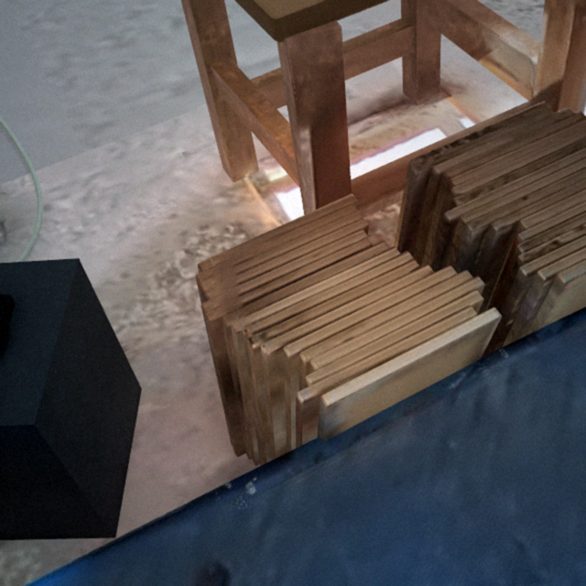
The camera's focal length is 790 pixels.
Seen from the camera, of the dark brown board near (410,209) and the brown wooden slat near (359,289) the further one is the dark brown board.
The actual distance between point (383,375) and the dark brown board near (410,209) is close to 17 cm.
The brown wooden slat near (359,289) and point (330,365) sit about 5 cm from each other.
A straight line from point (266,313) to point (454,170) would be 16 cm long.
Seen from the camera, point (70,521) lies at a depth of 60 cm.
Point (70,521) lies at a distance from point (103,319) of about 16 cm.
